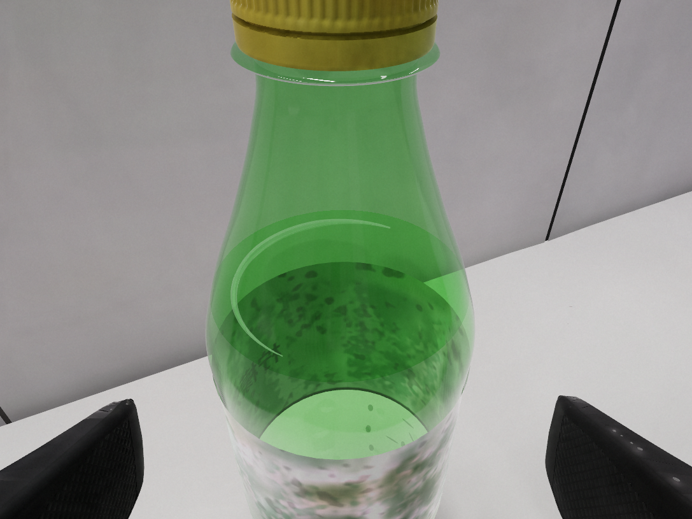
The spot at pixel <340, 63> lies at roughly 66 mm from the camera.
The camera's distance to the spot at pixel <219, 472> comes out to 264 mm.
In camera coordinates, the spot at pixel <505, 349> has a depth of 327 mm.
Looking through the camera, the spot at pixel <472, 358> is about 321 mm away.
The spot at pixel <622, 298> and the spot at pixel <633, 325> are 27 mm apart.
From the spot at pixel <505, 349> to the spot at pixel <472, 358> it is 25 mm.
The estimated depth of the spot at pixel <632, 311> from the camera is 353 mm.
